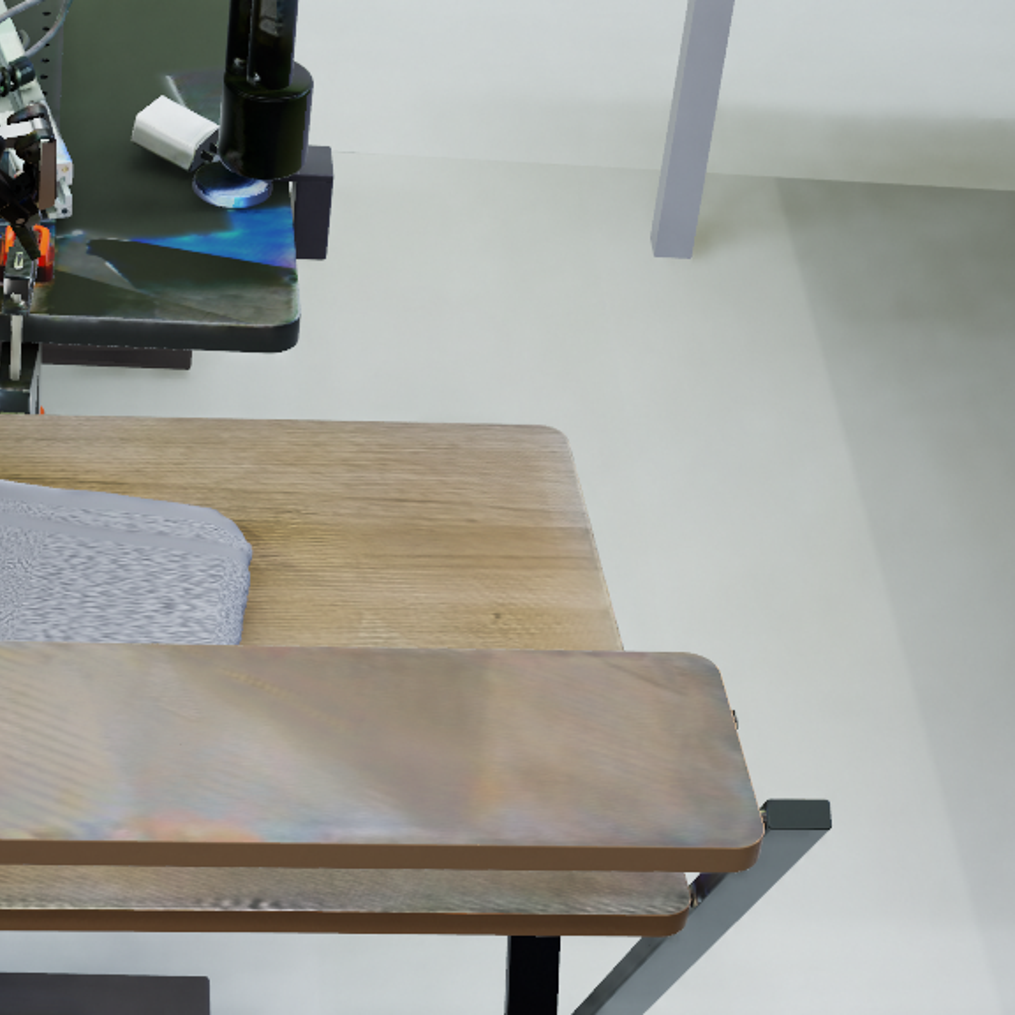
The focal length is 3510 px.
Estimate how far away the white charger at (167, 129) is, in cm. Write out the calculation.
Real size: about 5.7 cm
Opposite edges: (138, 114), (211, 153)
Apparent size = sqrt((211 - 138)^2 + (153 - 114)^2) = 83 px
Depth = focal length * real size / apparent size = 3510 * 5.7 / 83 = 241.0 cm
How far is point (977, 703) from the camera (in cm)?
312.2
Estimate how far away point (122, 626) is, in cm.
191.5
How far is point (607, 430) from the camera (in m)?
3.451
